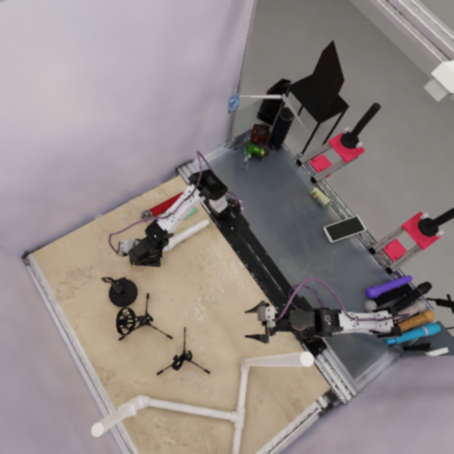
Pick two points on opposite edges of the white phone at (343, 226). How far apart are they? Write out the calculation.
True size ~ 8.0 cm
Endpoints: (341, 220), (347, 237)
Size in pixels = sqrt((347 - 341)**2 + (237 - 220)**2) = 18 px
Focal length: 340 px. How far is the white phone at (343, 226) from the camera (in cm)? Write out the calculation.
Distance from the camera = focal length * true size / size in pixels = 340 * 8.0 / 18 = 151.1 cm
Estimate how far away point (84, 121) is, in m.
1.012
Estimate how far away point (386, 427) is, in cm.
97.2
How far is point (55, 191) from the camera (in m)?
1.188
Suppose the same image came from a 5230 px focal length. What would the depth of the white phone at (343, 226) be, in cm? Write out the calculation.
Distance from the camera = focal length * true size / size in pixels = 5230 * 8.0 / 18 = 2324.4 cm
